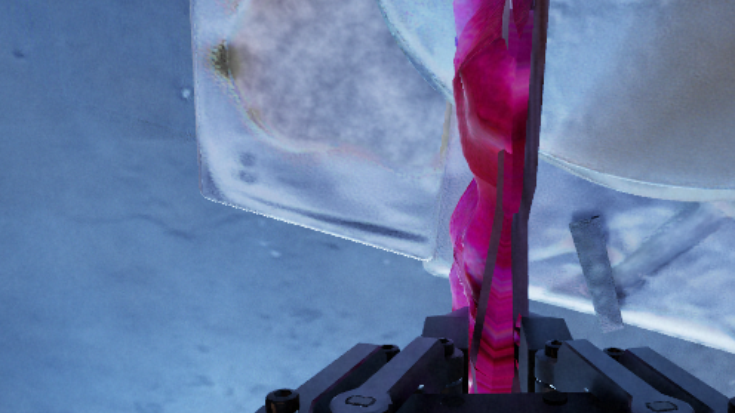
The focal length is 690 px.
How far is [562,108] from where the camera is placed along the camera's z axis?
14.18 inches

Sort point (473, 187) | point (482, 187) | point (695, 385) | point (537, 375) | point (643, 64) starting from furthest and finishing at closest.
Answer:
point (643, 64) > point (473, 187) > point (482, 187) > point (537, 375) > point (695, 385)

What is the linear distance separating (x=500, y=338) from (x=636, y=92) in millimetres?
205

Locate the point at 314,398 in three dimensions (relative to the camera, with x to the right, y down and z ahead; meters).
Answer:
(-0.009, 0.034, 0.125)

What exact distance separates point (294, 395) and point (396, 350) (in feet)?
0.147

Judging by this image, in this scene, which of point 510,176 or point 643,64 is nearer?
point 510,176

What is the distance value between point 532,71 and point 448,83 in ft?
0.699

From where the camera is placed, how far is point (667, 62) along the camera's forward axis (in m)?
0.332

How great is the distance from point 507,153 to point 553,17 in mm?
193

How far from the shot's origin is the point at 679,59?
0.329m

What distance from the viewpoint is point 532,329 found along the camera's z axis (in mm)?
182

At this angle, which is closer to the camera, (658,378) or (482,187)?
(658,378)

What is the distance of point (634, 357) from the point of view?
0.138 meters

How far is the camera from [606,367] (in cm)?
13.3

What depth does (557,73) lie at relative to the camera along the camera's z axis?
1.144 ft

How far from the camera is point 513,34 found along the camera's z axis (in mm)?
154

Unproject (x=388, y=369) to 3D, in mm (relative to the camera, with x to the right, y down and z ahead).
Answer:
(4, 32, 137)
